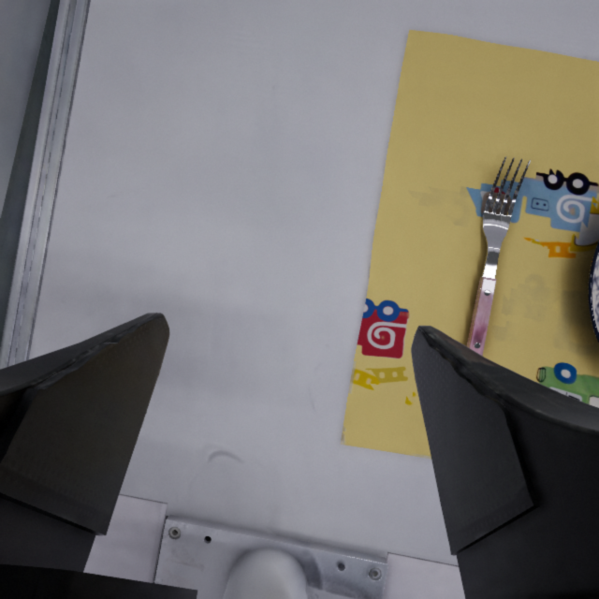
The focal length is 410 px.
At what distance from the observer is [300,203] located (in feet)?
1.184

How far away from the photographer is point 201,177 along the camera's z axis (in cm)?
36.3

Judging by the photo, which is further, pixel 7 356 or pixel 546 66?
pixel 7 356

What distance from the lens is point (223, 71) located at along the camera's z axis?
0.362 meters

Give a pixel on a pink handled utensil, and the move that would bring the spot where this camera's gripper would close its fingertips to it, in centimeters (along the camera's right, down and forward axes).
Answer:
[496,223], offset (17.5, -7.1, 21.2)

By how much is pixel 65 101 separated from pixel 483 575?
461 millimetres

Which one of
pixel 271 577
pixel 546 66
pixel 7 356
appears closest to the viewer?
pixel 271 577

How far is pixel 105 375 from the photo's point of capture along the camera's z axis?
0.104m

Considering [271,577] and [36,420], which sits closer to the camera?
[36,420]

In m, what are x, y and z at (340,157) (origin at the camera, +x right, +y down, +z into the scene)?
(0.036, -0.126, 0.359)

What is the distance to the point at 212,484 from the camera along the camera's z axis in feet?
1.202

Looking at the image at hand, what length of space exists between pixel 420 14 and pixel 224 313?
1.032 ft

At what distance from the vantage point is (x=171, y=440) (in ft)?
1.204

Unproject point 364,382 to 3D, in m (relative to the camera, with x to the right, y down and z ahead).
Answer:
(0.058, 0.073, 0.360)

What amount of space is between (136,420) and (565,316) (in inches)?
14.33

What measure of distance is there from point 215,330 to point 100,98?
23.3cm

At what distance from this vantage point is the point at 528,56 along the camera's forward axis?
0.351 meters

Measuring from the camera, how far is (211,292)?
1.195 ft
